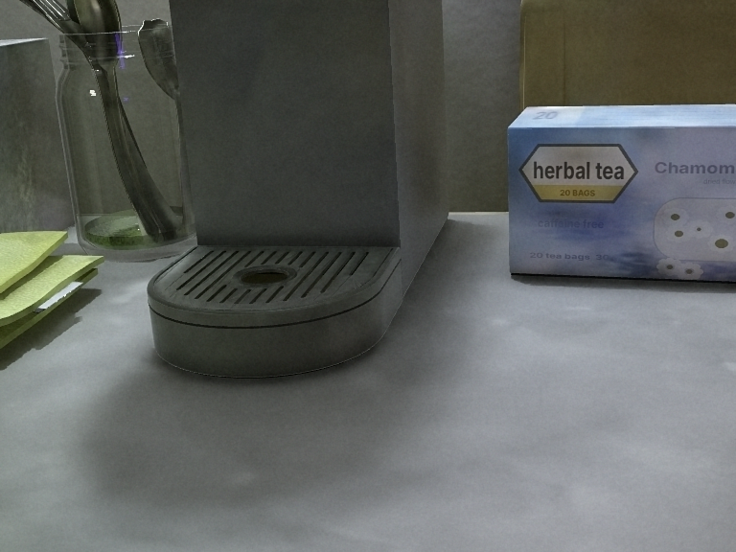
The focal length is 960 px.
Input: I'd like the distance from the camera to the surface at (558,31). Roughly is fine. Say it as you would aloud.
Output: Sixty-six centimetres.
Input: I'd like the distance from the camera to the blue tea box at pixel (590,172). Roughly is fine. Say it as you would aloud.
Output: Forty-eight centimetres.
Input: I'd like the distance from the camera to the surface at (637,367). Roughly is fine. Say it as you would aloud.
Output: Thirty-nine centimetres.
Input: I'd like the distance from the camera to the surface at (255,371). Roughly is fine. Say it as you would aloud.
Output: Forty centimetres.
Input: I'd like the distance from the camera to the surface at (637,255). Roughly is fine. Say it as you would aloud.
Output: Forty-nine centimetres.
